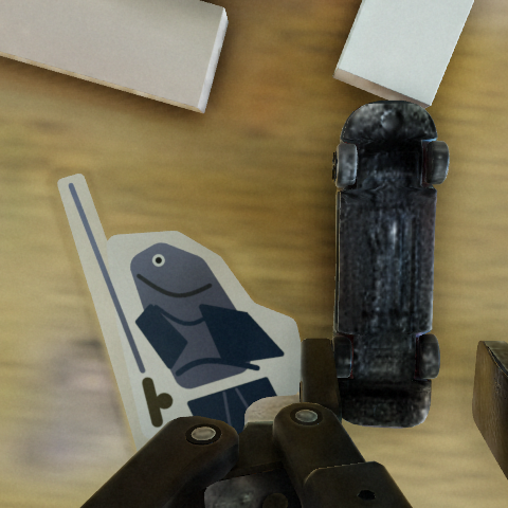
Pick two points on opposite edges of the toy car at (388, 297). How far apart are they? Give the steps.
Real size ≈ 7.7 cm
Opposite edges: (387, 427), (391, 100)
Apparent size = √((391 − 387)² + (427 − 100)²) = 327 px
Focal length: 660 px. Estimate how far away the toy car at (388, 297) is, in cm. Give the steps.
Depth = focal length × real size / apparent size = 660 × 7.7 / 327 = 15.5 cm
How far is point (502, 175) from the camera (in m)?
0.17
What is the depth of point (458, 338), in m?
0.18
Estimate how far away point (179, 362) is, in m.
0.18
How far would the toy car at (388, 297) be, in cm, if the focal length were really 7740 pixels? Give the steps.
Depth = focal length × real size / apparent size = 7740 × 7.7 / 327 = 182.3 cm
